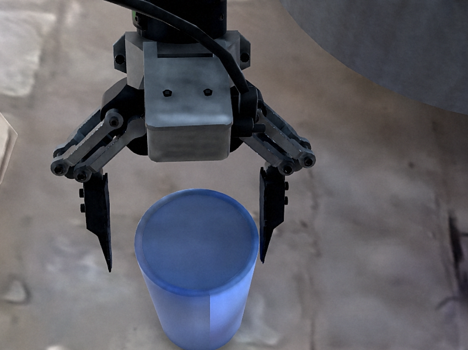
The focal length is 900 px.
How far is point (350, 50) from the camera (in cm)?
65.3
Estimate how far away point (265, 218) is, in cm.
54.2
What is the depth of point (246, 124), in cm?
45.1
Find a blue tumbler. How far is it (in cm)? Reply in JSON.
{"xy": [203, 234], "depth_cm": 55.3}
